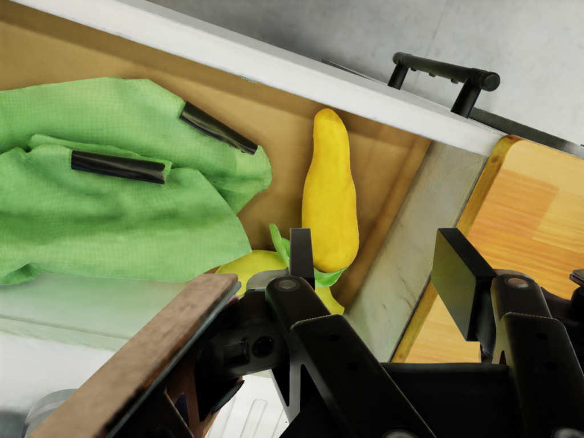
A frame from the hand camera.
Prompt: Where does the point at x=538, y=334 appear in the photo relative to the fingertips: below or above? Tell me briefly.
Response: The point at x=538, y=334 appears below the fingertips in the photo.

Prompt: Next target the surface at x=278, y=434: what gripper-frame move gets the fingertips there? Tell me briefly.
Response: Looks like 3.5 cm left, 14.8 cm down and 5.7 cm forward.

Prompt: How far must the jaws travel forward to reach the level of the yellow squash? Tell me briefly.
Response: About 10.8 cm, forward only.

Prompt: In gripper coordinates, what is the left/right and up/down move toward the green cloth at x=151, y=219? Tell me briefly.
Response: The gripper should go 10.7 cm left and 2.9 cm down.

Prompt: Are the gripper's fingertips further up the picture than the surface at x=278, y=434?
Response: Yes.

